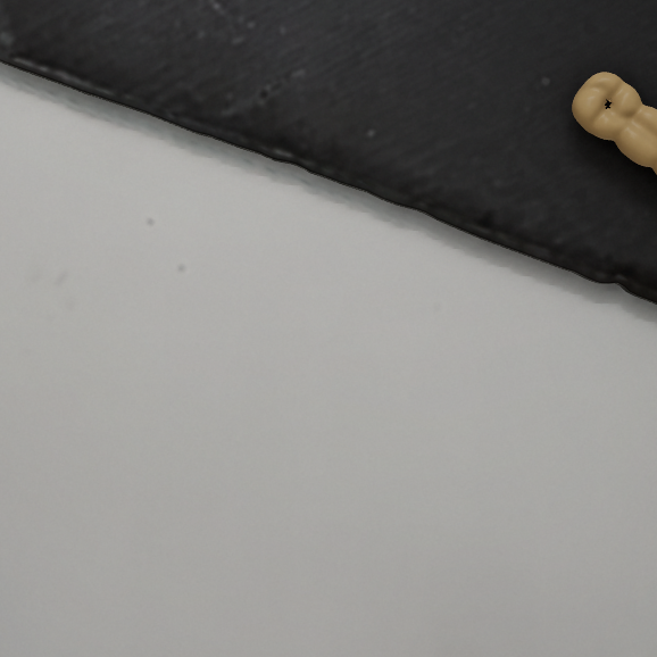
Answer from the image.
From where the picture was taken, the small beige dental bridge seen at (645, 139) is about 20.2 cm away.
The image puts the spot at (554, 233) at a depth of 21.1 cm.
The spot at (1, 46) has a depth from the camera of 21.1 cm.
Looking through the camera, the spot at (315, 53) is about 21.0 cm away.
